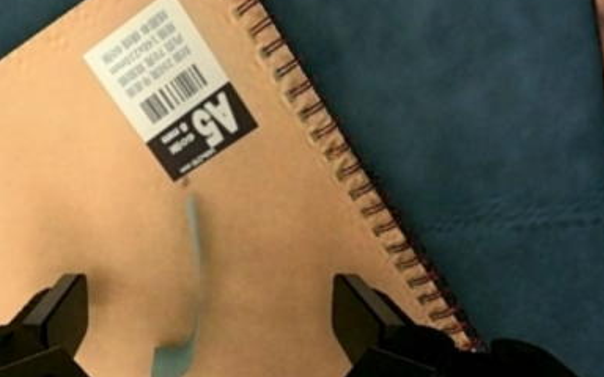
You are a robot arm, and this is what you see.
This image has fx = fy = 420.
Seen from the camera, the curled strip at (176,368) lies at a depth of 5.7 inches.
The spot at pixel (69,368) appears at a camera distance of 2.8 inches.
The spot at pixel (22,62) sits 4.9 inches from the camera.
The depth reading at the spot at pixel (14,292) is 5.4 inches.
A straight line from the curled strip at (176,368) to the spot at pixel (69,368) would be 3.1 inches long.
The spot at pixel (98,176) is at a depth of 5.4 inches.
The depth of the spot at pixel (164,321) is 6.1 inches.
